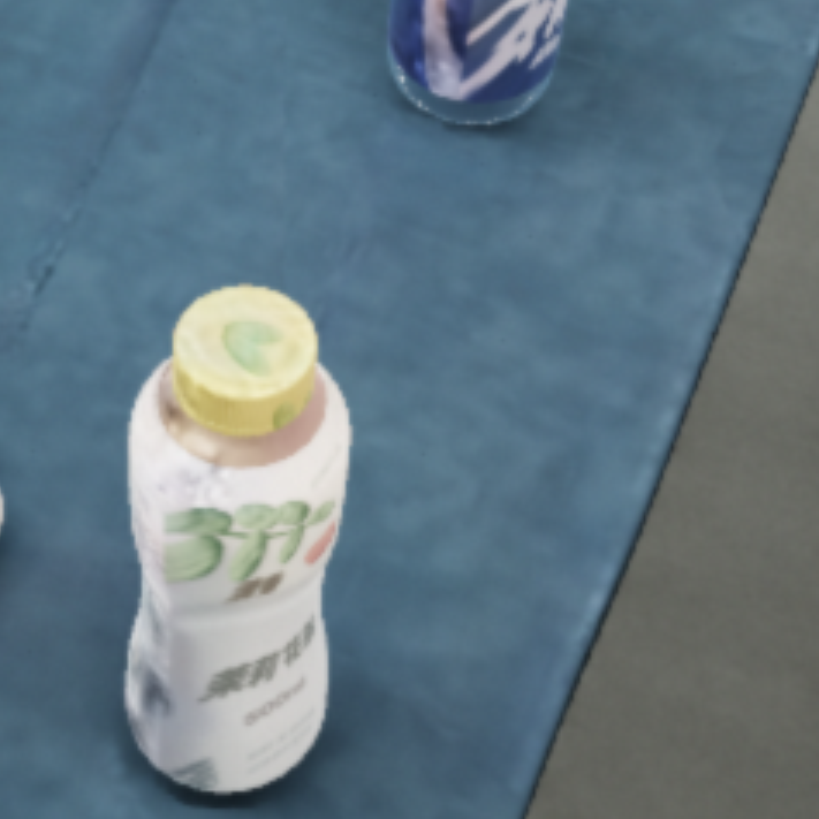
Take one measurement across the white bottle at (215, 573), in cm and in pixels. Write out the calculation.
True span ≈ 5.3 cm
Edges: (141, 572), (324, 575)
Span in pixels = √((324 - 141)² + (575 - 572)²) = 183 px
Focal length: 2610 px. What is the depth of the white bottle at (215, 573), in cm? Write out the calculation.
Distance from the camera = focal length · true span / span in pixels = 2610 · 5.3 / 183 = 75.6 cm
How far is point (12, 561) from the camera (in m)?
0.899
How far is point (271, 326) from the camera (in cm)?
71.8
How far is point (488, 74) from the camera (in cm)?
102.9
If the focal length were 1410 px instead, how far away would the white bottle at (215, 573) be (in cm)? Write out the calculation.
Distance from the camera = focal length · true span / span in pixels = 1410 · 5.3 / 183 = 40.8 cm
